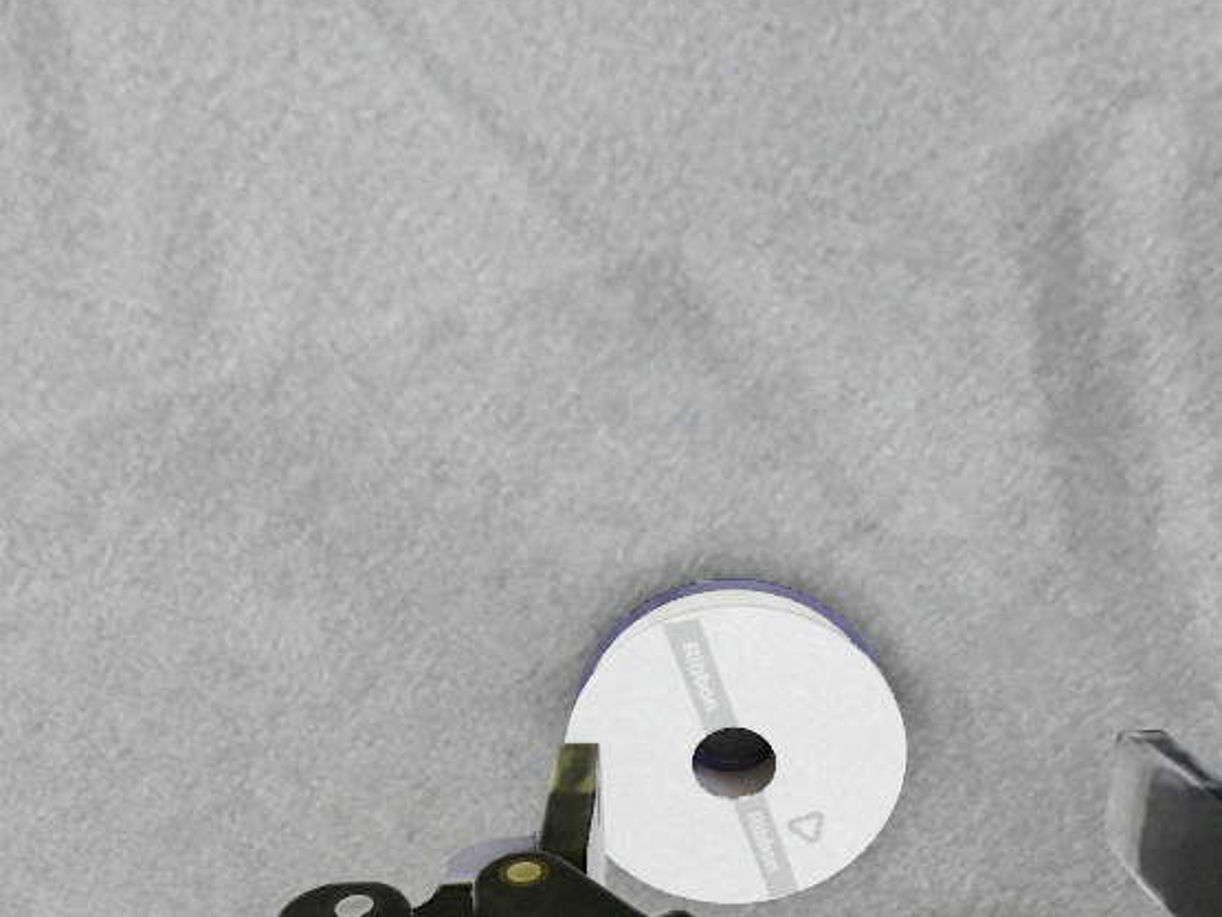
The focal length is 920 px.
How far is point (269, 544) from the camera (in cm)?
22.8
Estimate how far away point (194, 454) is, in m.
0.219
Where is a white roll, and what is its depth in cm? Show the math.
Position in the image: (656, 823)
Edge pixels: (680, 587), (794, 892)
Apparent span = √((794 − 680)² + (892 − 587)²) = 326 px
True span ≈ 8.4 cm
Distance = focal length × true span / apparent span = 920 × 8.4 / 326 = 23.7 cm
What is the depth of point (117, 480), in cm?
22.2
